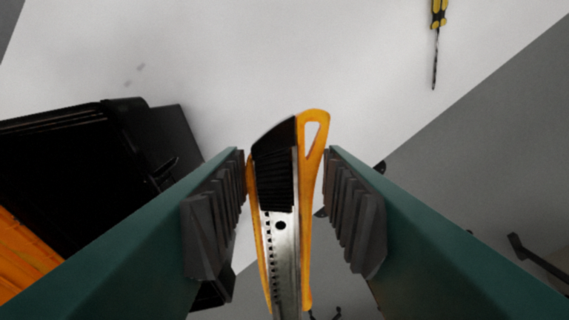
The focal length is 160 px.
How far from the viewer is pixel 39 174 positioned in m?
0.211

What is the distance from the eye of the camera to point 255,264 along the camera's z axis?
161.5cm

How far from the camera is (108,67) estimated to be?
26.1 cm

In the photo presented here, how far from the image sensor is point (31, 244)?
0.692ft

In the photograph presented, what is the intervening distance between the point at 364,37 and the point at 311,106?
5.43 inches

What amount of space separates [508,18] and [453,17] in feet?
0.340

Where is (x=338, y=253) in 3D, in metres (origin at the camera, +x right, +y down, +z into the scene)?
(0.544, 0.949, 1.668)

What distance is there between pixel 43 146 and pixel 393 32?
54.6 centimetres

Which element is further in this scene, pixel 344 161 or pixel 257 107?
pixel 257 107

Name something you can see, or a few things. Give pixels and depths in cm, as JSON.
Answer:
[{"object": "screwdriver", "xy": [436, 7], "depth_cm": 25.7}, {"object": "utility knife", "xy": [290, 220], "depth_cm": 8.1}]

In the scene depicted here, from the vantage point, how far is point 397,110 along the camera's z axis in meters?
0.333

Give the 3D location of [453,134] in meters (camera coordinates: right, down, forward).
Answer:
(1.255, -0.190, 1.226)

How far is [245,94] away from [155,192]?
20.4cm

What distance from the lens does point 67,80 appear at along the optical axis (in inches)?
10.37

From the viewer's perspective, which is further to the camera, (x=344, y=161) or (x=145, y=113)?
(x=145, y=113)

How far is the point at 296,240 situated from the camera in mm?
84

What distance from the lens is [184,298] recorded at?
0.113 feet
